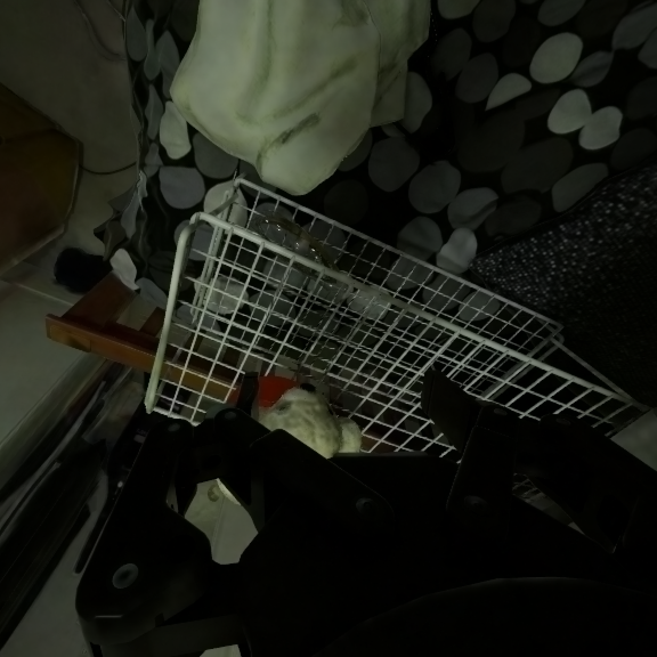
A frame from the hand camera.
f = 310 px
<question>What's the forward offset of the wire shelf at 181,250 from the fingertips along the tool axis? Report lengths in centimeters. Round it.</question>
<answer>9 cm</answer>
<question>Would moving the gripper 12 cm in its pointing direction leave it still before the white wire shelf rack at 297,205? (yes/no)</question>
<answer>Yes</answer>
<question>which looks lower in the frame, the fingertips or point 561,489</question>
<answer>Point 561,489</answer>
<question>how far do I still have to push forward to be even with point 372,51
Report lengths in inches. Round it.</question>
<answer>11 in</answer>
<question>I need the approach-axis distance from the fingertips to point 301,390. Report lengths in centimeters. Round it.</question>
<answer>7 cm</answer>
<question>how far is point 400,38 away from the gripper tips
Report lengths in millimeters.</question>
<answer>448 mm</answer>
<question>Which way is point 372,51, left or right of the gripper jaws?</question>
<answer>Right</answer>
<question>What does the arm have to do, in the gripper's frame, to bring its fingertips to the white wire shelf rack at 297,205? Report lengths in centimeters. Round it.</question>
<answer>Left by 1 cm / up by 11 cm / forward by 28 cm</answer>
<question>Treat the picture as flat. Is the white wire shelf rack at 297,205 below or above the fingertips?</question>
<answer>Above</answer>
